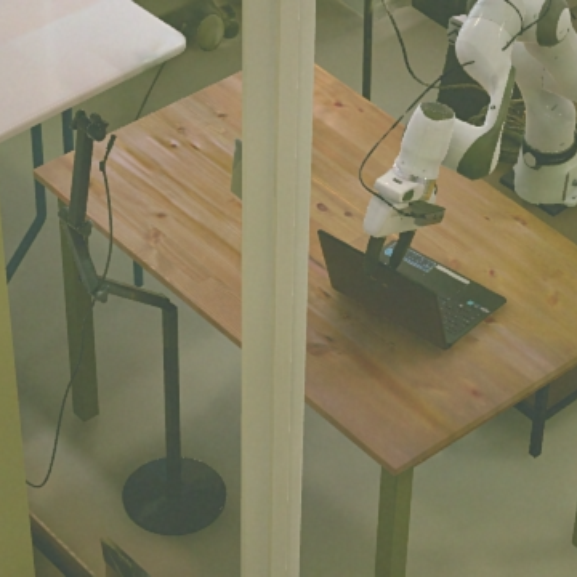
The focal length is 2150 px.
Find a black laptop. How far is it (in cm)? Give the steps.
Location: (417, 305)
Edge pixels: (319, 240), (477, 325)
Apparent size = √((477 − 319)² + (325 − 240)²) = 179 px
True size ≈ 36.5 cm
Distance from the camera = focal length × true size ÷ apparent size = 2150 × 36.5 ÷ 179 = 438.4 cm
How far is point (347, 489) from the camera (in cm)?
499.9
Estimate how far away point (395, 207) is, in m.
4.058
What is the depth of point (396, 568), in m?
4.298
